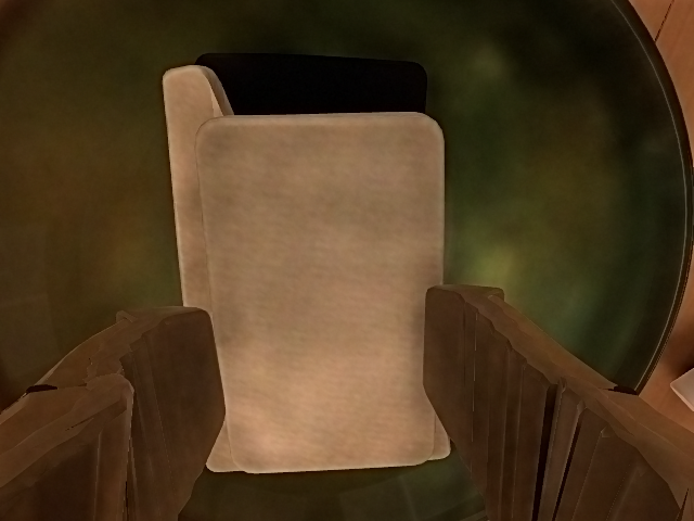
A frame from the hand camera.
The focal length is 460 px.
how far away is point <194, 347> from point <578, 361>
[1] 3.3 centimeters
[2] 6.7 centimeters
[2] 6.7 centimeters

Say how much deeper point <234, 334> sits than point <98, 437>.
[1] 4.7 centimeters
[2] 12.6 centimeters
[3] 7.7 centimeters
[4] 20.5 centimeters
[3] 7.7 centimeters

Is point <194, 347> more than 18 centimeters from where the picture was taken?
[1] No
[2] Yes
[1] No

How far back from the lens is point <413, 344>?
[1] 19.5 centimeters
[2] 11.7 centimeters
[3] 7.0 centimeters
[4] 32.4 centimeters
[2] 11.7 centimeters

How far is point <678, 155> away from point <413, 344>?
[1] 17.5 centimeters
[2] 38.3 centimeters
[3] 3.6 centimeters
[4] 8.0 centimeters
[4] 8.0 centimeters

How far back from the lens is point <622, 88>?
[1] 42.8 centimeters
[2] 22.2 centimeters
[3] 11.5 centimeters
[3] 11.5 centimeters

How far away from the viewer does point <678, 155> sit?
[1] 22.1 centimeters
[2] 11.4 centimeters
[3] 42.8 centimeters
[2] 11.4 centimeters

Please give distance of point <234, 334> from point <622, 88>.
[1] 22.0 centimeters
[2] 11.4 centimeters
[2] 11.4 centimeters

